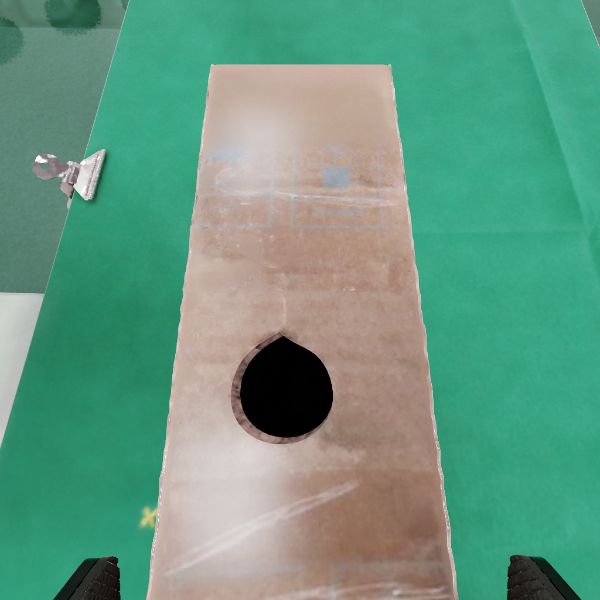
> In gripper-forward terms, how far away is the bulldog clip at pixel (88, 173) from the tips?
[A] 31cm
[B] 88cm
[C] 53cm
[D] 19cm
A
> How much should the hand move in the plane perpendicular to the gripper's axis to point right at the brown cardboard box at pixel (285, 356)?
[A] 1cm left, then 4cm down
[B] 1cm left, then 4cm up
B
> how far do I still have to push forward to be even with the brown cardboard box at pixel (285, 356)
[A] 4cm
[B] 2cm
A
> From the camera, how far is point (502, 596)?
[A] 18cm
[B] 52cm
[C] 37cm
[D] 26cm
D
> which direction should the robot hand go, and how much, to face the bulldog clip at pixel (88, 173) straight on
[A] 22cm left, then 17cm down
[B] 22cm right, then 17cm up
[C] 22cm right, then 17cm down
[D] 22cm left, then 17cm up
D
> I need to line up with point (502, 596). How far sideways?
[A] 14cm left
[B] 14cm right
B
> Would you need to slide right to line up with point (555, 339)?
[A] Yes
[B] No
A
